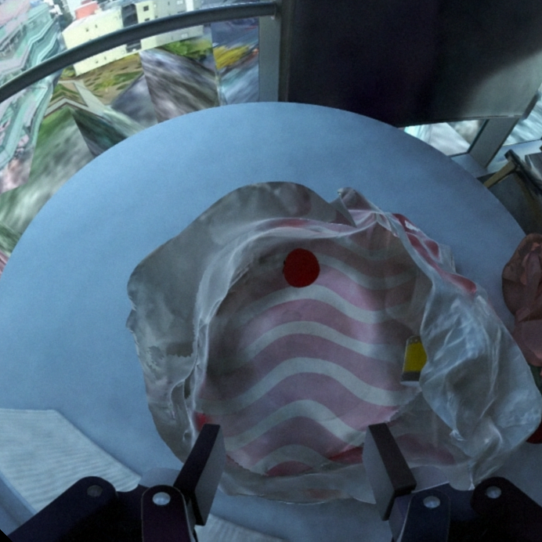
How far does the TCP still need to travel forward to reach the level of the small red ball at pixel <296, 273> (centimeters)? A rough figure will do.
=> 21 centimeters
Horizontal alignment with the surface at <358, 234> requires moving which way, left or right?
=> Right
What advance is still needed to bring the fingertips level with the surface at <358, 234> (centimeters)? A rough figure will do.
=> 29 centimeters
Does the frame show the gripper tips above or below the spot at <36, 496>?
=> Above
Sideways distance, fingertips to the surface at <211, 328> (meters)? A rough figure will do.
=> 0.09 meters left
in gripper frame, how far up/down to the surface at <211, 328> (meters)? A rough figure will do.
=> 0.02 meters down
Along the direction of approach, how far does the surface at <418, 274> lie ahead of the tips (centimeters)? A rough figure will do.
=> 26 centimeters
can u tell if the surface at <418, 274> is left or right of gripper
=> Right
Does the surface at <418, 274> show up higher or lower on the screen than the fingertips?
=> Higher
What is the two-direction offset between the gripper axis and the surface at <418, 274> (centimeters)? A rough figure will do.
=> 17 centimeters right / 3 centimeters up
